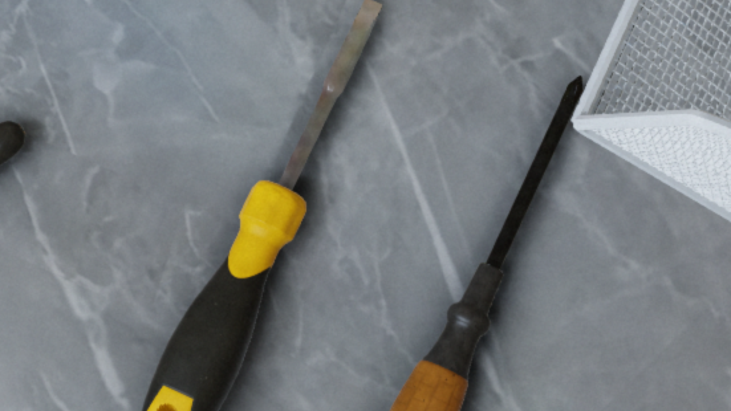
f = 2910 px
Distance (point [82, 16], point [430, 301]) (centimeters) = 17
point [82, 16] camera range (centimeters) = 107
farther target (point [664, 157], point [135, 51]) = point [135, 51]
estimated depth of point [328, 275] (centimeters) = 104
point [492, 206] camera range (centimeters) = 103
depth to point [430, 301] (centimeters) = 103
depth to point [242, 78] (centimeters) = 105
